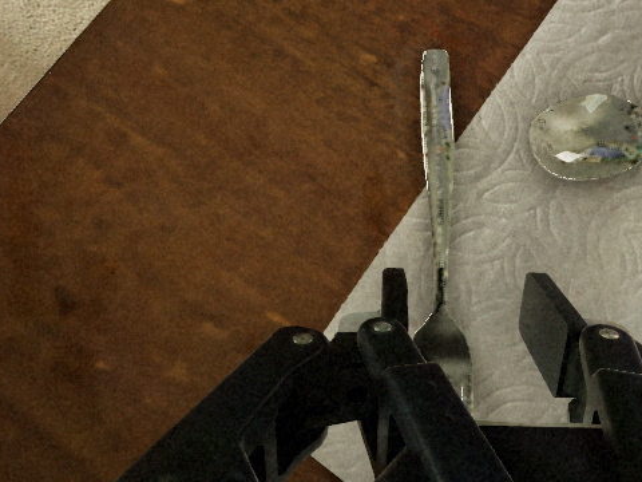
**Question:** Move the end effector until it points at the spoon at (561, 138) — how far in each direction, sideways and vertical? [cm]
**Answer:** 5.3 right and 4.0 up

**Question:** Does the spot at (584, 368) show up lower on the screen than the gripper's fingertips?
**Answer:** yes

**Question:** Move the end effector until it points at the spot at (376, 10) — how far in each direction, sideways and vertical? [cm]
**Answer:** 2.8 left and 9.4 up

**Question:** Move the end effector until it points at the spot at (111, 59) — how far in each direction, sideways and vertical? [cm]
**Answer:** 15.2 left and 7.2 up

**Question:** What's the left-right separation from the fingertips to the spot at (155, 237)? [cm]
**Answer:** 12.4 left

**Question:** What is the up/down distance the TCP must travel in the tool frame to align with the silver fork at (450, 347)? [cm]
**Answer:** 4.0 down

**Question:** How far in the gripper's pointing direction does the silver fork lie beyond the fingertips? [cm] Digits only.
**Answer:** 3.3

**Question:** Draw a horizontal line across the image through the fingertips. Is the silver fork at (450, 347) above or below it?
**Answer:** below

